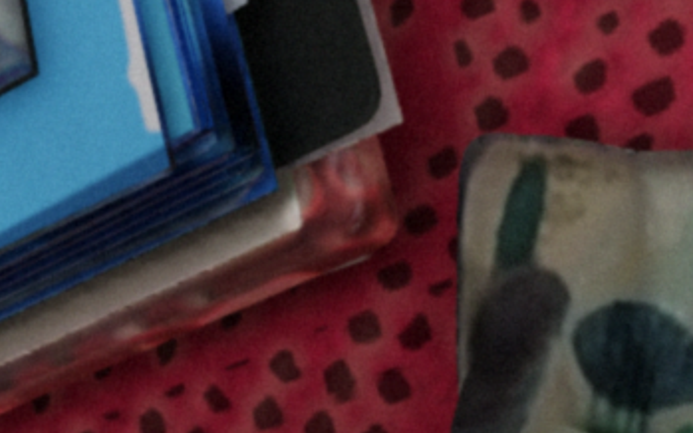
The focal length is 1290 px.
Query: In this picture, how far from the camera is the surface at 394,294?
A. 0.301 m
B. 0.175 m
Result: A
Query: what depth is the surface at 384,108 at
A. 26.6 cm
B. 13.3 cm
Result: A
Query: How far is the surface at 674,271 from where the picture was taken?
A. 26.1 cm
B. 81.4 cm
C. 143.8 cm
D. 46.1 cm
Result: A
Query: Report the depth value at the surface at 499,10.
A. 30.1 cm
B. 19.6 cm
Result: A
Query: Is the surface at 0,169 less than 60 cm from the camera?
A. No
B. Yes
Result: B
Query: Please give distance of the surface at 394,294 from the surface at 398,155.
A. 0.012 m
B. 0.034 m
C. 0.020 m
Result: B
